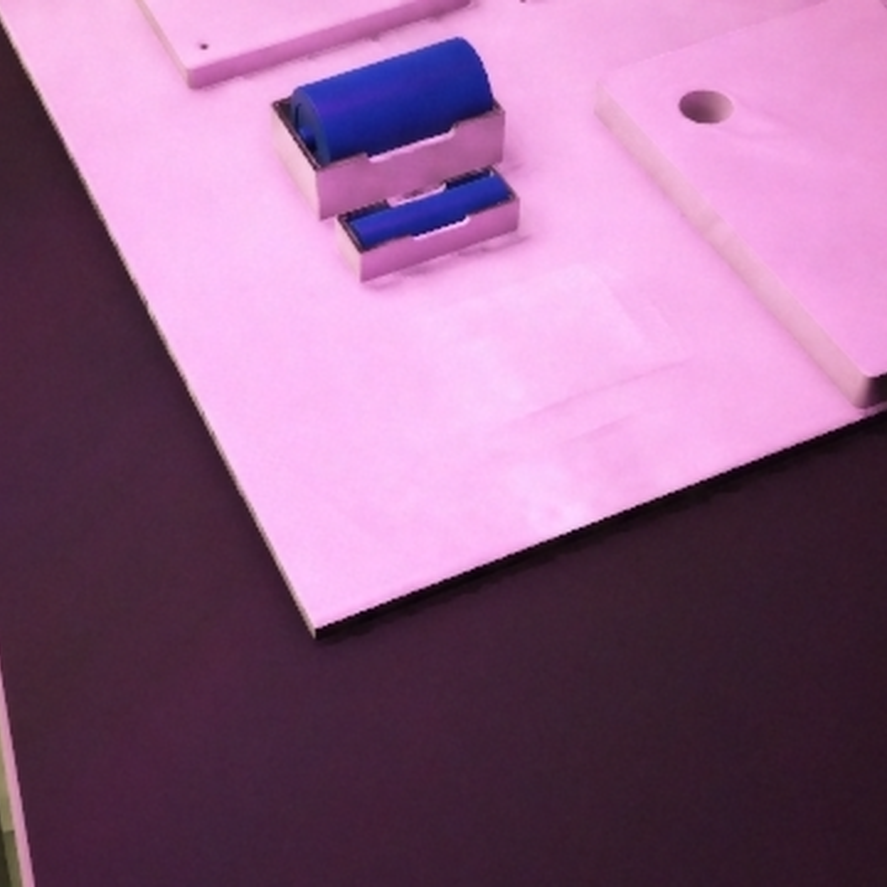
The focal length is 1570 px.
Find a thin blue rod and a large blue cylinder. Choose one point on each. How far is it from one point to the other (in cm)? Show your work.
Thin blue rod: at (427, 215), depth ≈ 48.4 cm
Large blue cylinder: at (392, 87), depth ≈ 49.5 cm
Gap across the image ≈ 4.3 cm
Depth gap = 49.5 - 48.4 = 1.1 cm
Straight-line distance = √(gap across the image² + depth gap²) = √(4.3² + 1.1²) = 4.4 cm
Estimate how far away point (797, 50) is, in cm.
52.3
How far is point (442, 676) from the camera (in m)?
0.402
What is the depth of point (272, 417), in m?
0.454
